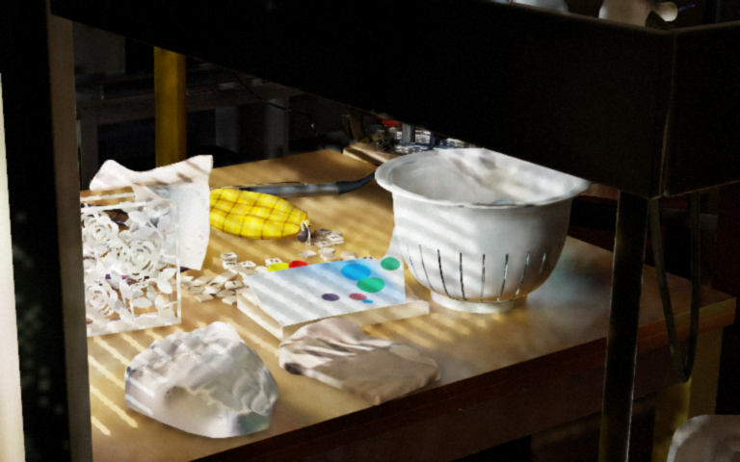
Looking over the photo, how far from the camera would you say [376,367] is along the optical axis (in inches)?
62.86

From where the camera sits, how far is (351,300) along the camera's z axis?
68.94 inches

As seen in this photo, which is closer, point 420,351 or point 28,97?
point 28,97

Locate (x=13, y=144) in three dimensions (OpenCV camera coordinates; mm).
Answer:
(-301, -73, 1228)

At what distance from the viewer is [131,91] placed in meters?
3.632

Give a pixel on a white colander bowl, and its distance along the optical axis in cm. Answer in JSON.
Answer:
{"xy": [454, 169], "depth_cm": 190.8}

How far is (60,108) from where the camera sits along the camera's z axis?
1159 mm

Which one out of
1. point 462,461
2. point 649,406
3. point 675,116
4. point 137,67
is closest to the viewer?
point 675,116

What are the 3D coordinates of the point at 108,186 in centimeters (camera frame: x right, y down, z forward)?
(-29.6, -5.1, 164.6)

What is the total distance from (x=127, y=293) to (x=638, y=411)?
1854 mm

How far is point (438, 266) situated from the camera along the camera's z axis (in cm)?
174.4

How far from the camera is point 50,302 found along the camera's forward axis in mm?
1221

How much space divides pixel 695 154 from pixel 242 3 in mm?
349

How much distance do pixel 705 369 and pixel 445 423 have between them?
431 mm

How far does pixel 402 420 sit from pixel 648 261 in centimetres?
96.4

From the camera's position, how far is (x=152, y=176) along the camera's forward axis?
1663mm

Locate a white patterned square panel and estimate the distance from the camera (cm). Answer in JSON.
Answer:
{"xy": [95, 307], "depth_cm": 168.2}

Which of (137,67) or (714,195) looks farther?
(137,67)

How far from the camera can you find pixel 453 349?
1673mm
